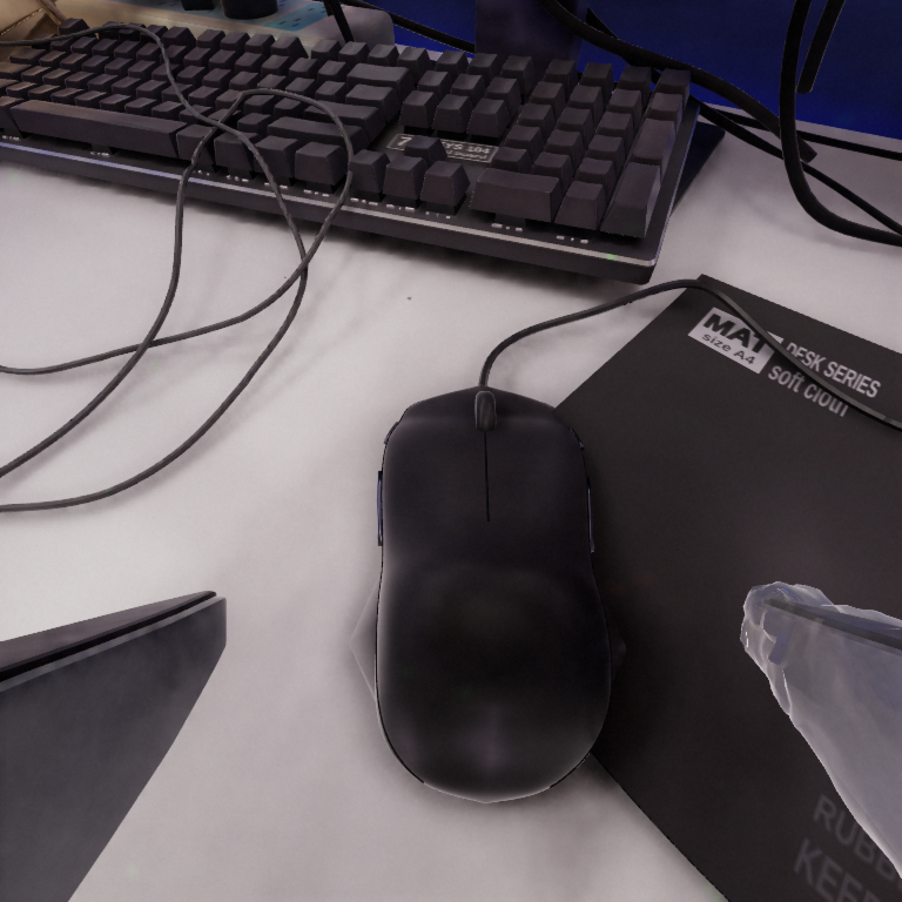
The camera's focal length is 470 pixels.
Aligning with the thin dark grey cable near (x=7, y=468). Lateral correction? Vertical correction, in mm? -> Left by 161mm, then up by 16mm.
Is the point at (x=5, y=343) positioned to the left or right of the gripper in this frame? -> Left.
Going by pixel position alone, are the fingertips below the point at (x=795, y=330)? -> Yes.
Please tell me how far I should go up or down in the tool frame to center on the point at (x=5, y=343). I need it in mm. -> Up by 65mm.
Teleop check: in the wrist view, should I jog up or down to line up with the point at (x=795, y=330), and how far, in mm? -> Up by 69mm.
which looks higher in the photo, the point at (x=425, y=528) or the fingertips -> The point at (x=425, y=528).
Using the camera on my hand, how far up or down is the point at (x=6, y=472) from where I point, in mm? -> Up by 14mm.
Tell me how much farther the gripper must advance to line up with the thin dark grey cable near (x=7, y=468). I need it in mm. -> 92mm.
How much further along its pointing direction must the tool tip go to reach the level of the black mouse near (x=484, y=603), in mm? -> 22mm.
